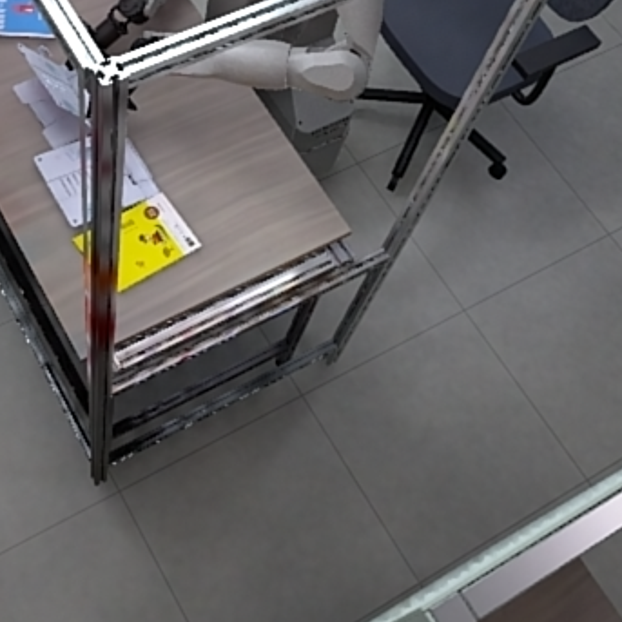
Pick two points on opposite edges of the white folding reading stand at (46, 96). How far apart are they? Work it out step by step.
Real span ≈ 22.3 cm
Edge pixels: (46, 47), (46, 137)
Apparent span = 137 − 47 = 90 px
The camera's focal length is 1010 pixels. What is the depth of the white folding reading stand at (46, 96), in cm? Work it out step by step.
Depth = focal length × real span ÷ apparent span = 1010 × 22.3 ÷ 90 = 250.3 cm
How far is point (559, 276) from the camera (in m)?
3.201
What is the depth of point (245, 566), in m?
2.698
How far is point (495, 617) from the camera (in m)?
1.959
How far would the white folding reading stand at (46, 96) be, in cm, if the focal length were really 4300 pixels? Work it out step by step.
Depth = focal length × real span ÷ apparent span = 4300 × 22.3 ÷ 90 = 1065.4 cm
